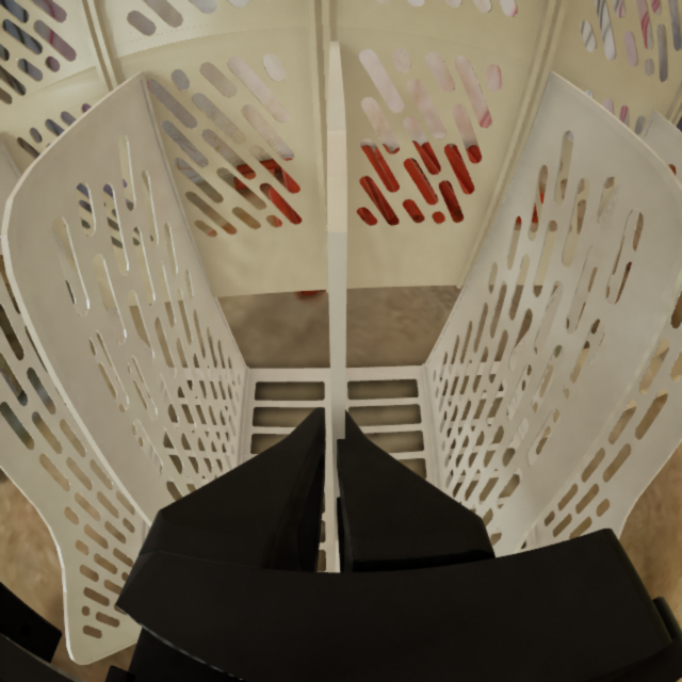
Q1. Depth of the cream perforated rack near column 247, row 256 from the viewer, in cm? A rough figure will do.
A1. 18 centimetres

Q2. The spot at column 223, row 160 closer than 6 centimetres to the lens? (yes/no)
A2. No

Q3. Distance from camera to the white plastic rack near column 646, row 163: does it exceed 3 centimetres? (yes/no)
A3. Yes

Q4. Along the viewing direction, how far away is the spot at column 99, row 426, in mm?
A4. 86 millimetres

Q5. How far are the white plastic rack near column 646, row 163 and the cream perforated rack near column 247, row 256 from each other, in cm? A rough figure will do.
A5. 18 centimetres

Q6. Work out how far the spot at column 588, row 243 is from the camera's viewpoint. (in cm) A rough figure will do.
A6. 9 centimetres

